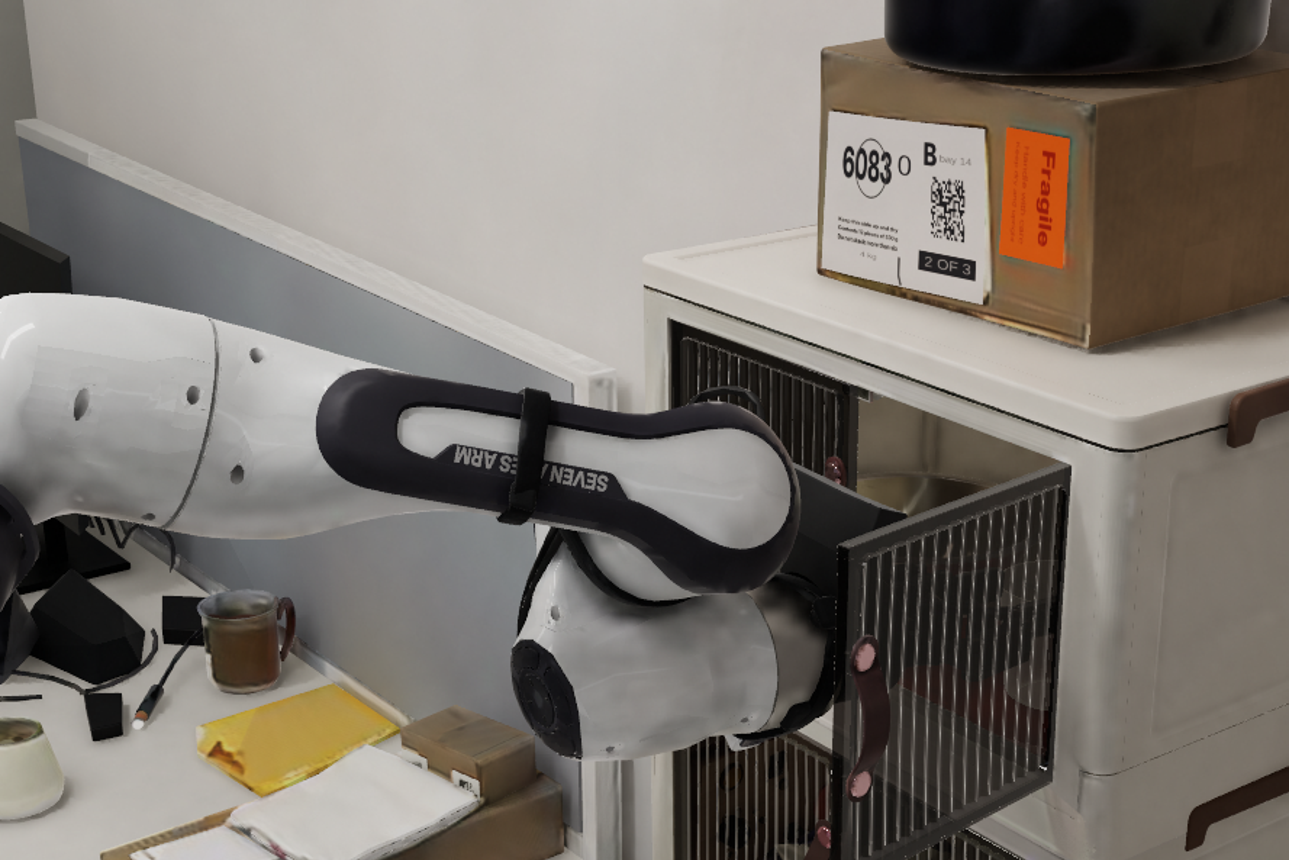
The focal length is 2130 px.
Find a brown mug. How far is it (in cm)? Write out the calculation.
Position in the image: (238, 635)
Endpoints: (243, 589), (258, 691)
Size in the image = sqrt((258 - 243)**2 + (691 - 589)**2) = 103 px
Actual size ~ 13.9 cm
Depth = focal length * actual size / size in the image = 2130 * 13.9 / 103 = 287.4 cm
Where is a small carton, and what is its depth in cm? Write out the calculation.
Position in the image: (474, 762)
Endpoints: (400, 728), (534, 782)
Size in the image = sqrt((534 - 400)**2 + (782 - 728)**2) = 144 px
Actual size ~ 15.7 cm
Depth = focal length * actual size / size in the image = 2130 * 15.7 / 144 = 232.2 cm
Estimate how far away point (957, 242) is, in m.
1.350
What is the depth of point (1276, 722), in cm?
134.4
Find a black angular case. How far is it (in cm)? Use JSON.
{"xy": [96, 635], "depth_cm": 282.2}
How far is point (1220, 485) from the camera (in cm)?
123.9
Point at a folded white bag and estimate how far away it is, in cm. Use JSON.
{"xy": [321, 841], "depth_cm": 215.7}
